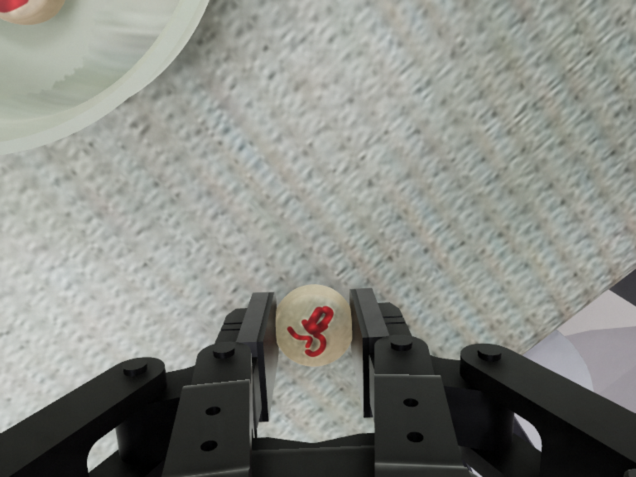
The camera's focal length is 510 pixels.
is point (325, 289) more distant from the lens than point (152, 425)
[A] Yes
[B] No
A
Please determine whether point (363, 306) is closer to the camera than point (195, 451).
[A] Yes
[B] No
B
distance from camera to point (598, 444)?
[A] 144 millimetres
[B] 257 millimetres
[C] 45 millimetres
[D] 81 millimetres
D
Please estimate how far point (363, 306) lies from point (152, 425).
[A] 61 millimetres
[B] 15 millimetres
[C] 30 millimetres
A
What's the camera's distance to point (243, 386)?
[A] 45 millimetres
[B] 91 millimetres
B
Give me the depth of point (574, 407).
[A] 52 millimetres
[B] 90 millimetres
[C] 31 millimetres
B
